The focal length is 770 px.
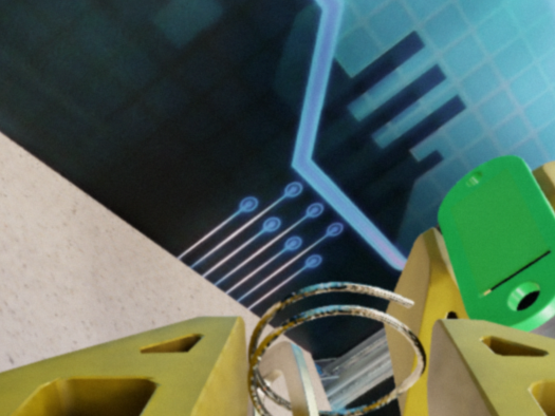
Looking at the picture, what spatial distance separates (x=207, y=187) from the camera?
0.683 m

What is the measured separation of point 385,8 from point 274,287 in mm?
309

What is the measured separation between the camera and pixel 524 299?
23.0 centimetres

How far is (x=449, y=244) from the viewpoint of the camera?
5.85 inches

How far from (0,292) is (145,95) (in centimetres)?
20.6

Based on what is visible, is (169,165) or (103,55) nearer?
(103,55)

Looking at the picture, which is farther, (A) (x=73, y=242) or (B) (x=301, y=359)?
(A) (x=73, y=242)

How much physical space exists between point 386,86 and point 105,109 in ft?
0.774

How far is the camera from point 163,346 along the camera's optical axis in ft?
0.268

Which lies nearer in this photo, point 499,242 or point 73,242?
point 499,242

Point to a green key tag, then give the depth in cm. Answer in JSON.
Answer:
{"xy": [504, 205], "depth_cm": 14.4}

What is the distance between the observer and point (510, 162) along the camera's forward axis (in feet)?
0.501

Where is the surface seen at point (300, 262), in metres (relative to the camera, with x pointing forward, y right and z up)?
(0.775, 0.023, -0.054)

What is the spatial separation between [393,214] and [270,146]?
0.166m

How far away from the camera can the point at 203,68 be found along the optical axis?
0.607 meters

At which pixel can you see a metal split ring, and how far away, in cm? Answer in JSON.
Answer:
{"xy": [335, 309], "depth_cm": 8.5}

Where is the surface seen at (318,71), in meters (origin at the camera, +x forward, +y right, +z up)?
(0.637, 0.034, 0.113)

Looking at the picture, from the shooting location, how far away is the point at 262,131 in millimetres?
660

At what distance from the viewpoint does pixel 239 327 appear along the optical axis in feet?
0.291
